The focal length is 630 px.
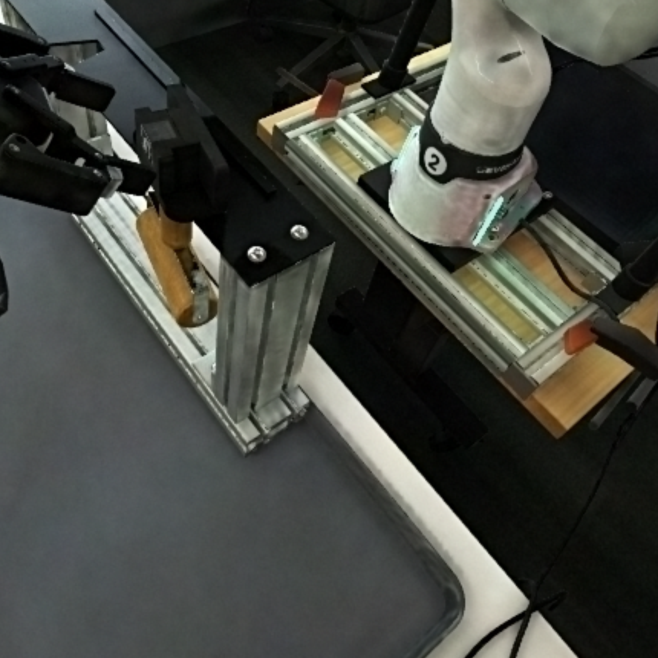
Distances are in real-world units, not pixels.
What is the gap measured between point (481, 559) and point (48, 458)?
0.431 m

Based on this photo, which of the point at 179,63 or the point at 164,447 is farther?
the point at 179,63

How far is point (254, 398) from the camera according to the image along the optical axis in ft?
2.063

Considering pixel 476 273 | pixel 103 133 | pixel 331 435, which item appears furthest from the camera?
pixel 476 273

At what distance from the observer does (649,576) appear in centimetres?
139.4

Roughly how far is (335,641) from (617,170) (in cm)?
66.7

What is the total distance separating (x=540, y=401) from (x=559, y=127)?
1.266ft

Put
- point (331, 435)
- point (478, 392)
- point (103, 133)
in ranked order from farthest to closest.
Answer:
point (478, 392), point (103, 133), point (331, 435)

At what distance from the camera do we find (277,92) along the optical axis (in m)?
1.966

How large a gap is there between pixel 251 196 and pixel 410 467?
1.140 ft

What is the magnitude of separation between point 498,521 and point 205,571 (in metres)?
0.956

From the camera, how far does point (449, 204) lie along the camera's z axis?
755mm

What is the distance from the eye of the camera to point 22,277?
715 millimetres

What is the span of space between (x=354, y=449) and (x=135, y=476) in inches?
8.77

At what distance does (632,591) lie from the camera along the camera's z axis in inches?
53.93

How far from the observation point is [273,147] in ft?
3.121

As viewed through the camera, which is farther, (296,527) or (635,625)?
(635,625)

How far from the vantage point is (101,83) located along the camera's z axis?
42.8 cm

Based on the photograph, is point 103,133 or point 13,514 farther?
point 103,133

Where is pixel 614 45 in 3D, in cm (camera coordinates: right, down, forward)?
(23.4, -23.4, 51.3)

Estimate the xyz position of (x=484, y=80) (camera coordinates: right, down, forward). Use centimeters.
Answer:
(15.6, -25.1, 62.5)

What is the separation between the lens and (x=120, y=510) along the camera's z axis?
0.600m

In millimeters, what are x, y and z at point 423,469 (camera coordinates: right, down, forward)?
(205, 305, 1430)
